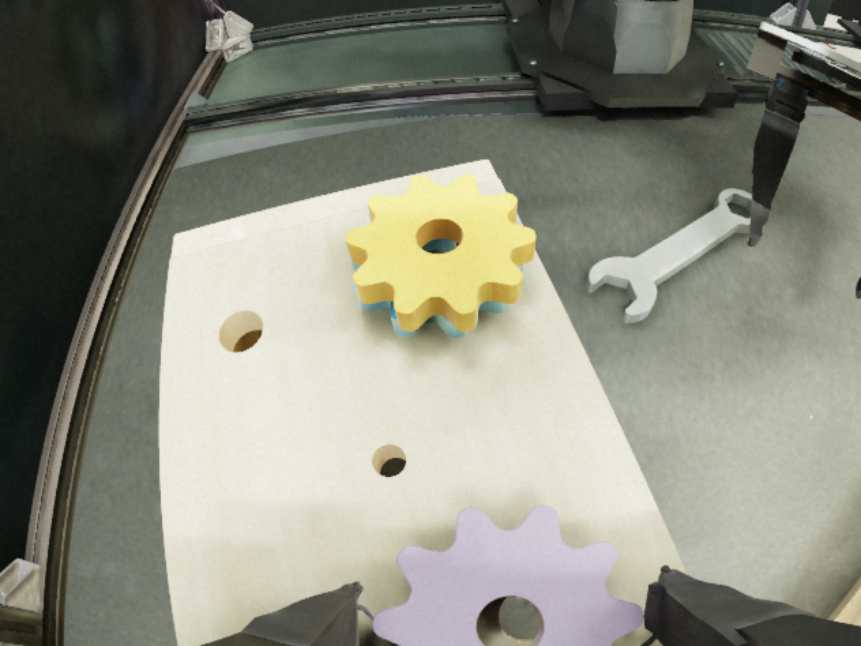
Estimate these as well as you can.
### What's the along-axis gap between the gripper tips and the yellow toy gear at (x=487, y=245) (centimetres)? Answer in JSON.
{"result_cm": 6.0}

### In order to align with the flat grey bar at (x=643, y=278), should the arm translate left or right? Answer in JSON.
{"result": "right"}

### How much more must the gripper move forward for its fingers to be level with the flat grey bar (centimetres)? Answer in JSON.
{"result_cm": 22.0}

